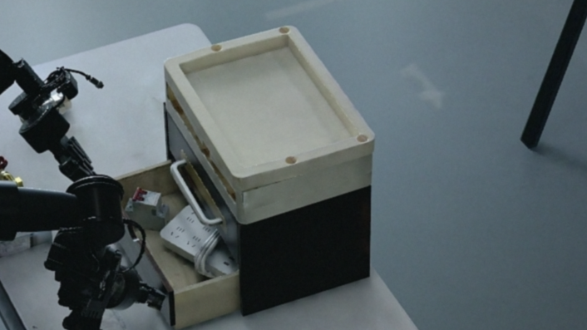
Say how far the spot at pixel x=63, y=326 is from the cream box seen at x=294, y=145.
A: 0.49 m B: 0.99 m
A: 0.49 m
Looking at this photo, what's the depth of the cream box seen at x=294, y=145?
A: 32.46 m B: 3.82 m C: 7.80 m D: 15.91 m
B: 3.82 m
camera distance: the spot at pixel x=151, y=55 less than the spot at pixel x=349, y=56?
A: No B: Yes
B: Yes
